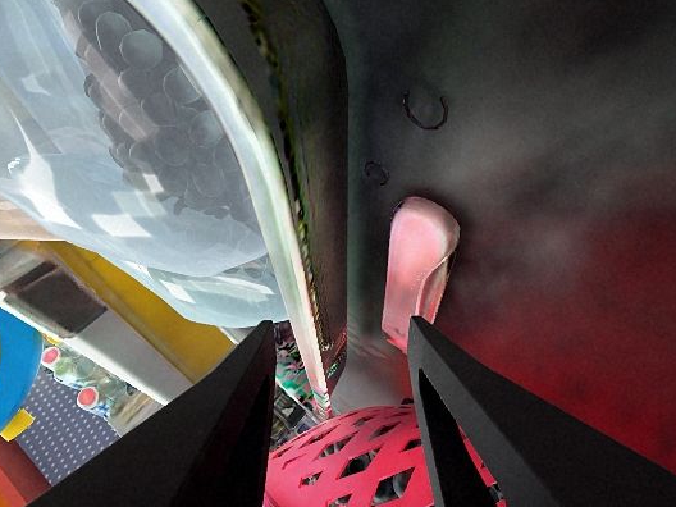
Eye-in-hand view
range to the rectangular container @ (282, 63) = 3 in.
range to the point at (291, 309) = 5 in.
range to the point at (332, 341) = 9 in.
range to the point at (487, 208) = 5 in.
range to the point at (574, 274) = 4 in.
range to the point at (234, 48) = 3 in.
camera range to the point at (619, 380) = 5 in.
